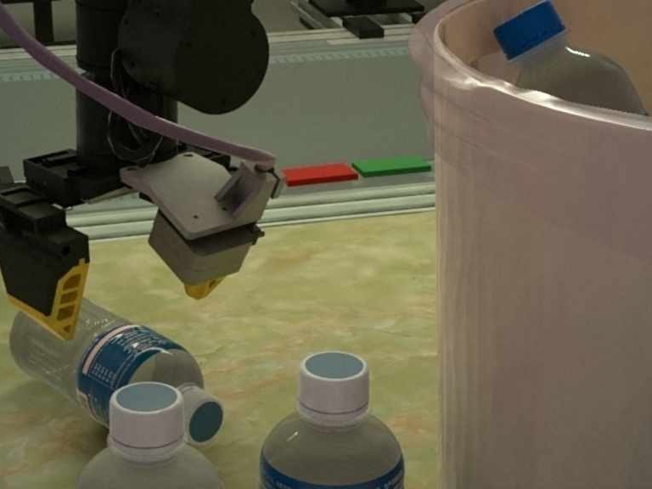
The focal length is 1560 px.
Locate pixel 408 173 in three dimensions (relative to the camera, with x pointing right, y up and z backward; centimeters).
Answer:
(7.3, 6.3, -138.4)

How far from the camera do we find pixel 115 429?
627 millimetres

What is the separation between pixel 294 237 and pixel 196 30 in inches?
19.44

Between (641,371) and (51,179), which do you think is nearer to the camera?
(641,371)

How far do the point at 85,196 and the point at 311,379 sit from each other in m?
0.241

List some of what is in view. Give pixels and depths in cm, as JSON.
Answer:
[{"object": "red block", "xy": [333, 174], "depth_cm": 136.0}, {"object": "green block", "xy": [401, 167], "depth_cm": 138.1}]

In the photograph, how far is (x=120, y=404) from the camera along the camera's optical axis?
2.052 ft

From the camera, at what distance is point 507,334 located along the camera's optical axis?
631mm

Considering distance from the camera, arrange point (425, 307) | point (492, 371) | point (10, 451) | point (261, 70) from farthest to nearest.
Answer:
point (425, 307), point (10, 451), point (261, 70), point (492, 371)

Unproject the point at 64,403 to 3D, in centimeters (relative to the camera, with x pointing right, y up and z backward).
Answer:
(-16.5, -10.1, -97.9)

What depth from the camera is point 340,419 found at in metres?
0.656

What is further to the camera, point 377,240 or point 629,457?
point 377,240

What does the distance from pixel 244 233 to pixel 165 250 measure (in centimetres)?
4.4

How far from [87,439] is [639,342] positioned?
444mm

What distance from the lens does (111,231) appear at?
1258mm

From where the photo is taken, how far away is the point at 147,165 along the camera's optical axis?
0.857 m

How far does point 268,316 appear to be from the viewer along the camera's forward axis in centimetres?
110.8

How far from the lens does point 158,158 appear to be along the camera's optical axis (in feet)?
2.832
